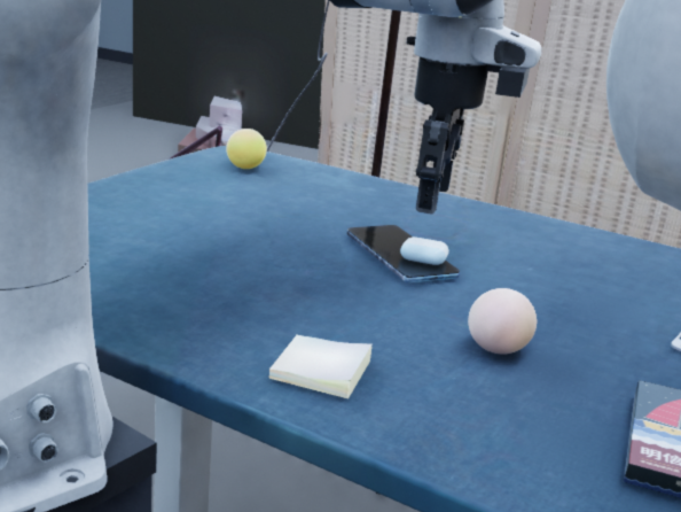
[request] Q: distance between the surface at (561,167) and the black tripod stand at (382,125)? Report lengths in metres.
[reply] 0.38 m
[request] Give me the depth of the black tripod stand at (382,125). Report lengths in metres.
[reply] 1.76 m
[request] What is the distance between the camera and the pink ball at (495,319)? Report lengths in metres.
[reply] 0.83 m
